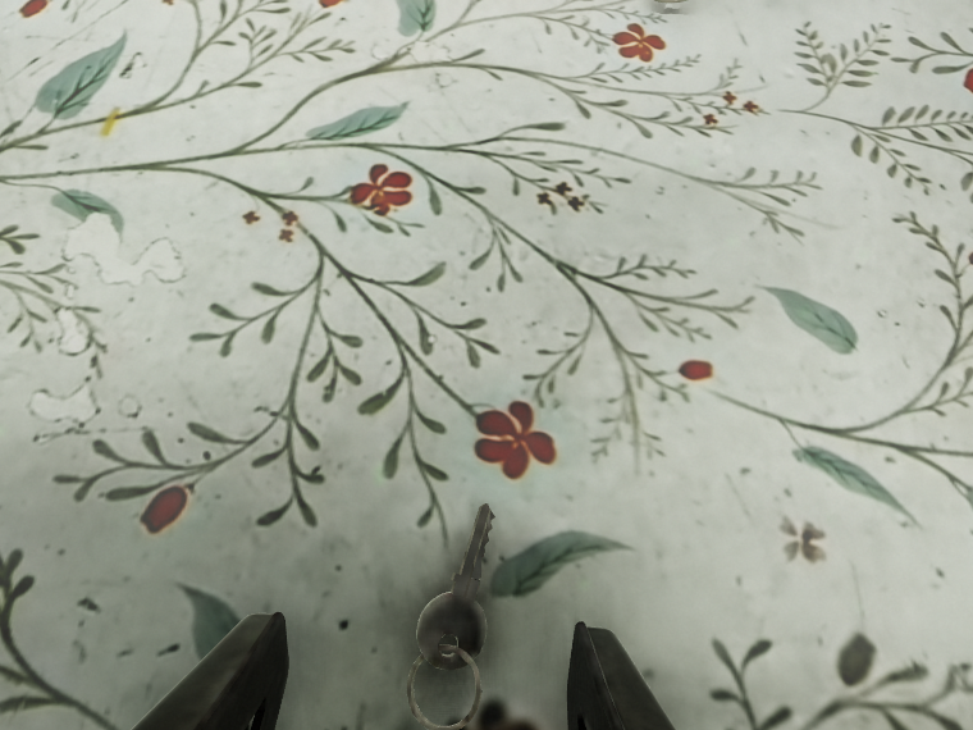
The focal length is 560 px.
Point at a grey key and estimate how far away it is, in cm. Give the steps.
Location: (443, 611)
Endpoints: (420, 615), (486, 620)
Size in pixels = sqrt((486 - 420)^2 + (620 - 615)^2) = 66 px
True size: about 1.4 cm
Distance from the camera = focal length * true size / size in pixels = 560 * 1.4 / 66 = 11.9 cm
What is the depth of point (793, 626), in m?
0.122
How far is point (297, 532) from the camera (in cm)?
12.3
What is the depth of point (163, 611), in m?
0.117
